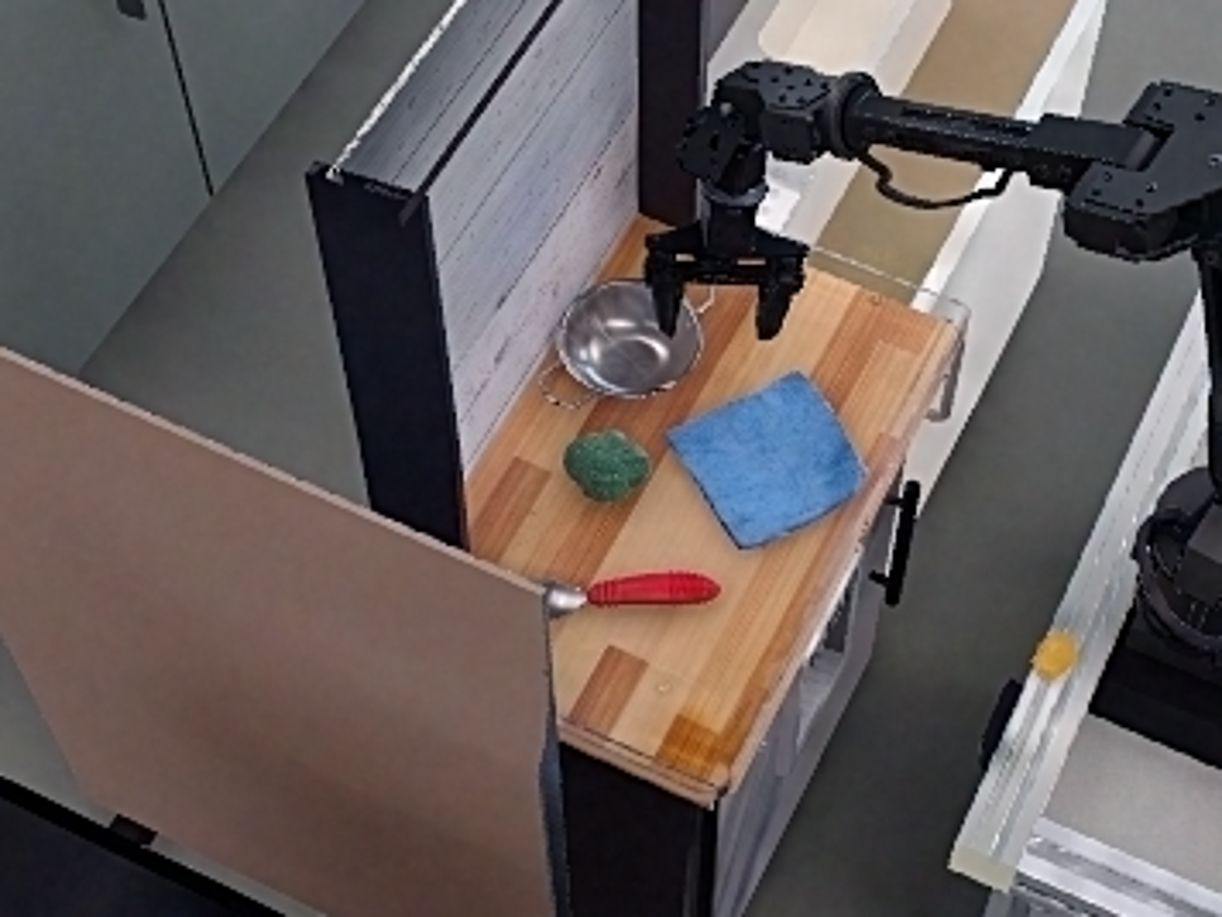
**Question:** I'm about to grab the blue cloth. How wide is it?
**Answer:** approx. 10 centimeters

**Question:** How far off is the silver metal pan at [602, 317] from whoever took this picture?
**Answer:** approx. 154 centimeters

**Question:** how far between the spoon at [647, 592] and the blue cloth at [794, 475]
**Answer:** approx. 13 centimeters

